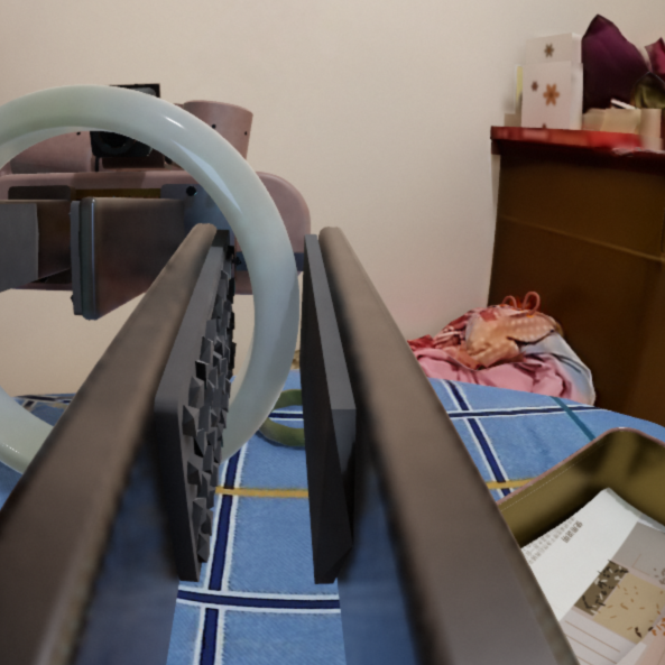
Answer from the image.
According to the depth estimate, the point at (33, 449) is 8.5 cm from the camera.
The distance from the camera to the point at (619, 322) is 112.0 cm.
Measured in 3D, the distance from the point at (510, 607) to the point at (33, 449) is 8.7 cm.
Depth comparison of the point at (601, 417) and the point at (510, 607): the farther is the point at (601, 417).
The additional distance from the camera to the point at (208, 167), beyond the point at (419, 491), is 3.8 cm.
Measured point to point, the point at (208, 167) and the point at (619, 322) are 125.1 cm apart.
